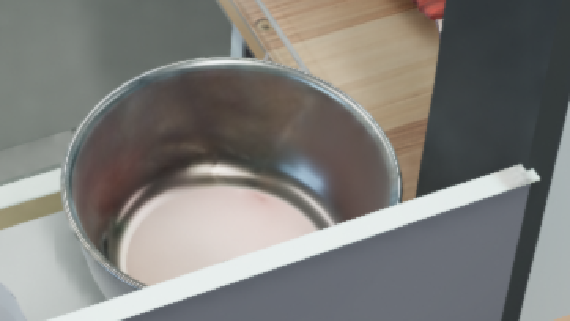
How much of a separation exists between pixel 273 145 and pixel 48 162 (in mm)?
489

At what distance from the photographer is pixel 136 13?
123.2cm

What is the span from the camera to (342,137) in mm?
772

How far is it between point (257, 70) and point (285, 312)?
0.123m

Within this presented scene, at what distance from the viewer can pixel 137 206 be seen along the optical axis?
783mm

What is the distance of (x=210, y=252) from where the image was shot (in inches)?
30.40

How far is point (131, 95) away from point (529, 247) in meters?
0.155

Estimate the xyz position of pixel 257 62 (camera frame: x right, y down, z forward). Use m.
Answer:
(-0.010, -0.036, 0.773)

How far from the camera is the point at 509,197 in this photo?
693mm

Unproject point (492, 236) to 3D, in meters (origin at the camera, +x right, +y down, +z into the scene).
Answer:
(0.069, 0.026, 0.706)

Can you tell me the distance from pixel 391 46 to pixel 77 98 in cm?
41.3

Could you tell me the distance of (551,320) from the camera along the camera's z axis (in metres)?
0.788

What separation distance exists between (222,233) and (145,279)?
36 millimetres

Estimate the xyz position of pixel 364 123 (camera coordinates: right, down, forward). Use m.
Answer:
(0.029, -0.013, 0.757)

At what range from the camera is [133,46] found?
1251 millimetres

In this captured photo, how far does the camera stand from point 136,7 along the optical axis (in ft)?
4.030

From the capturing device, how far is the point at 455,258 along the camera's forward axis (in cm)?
70.5
